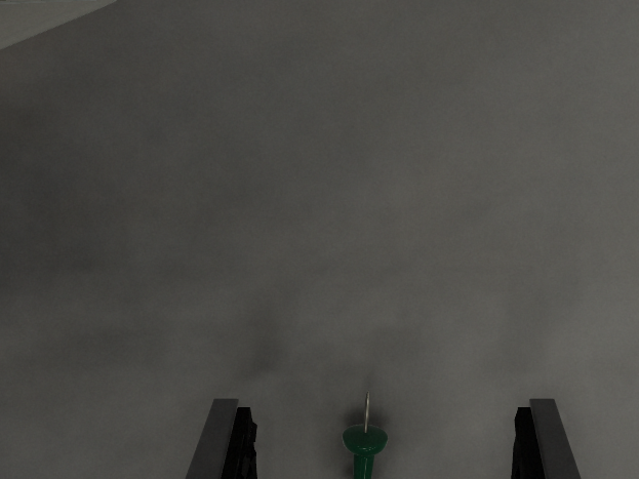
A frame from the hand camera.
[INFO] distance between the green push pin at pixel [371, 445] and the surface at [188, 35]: 84mm
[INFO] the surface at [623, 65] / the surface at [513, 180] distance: 29mm
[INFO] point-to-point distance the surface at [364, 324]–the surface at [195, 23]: 65mm
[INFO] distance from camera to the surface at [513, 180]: 187mm
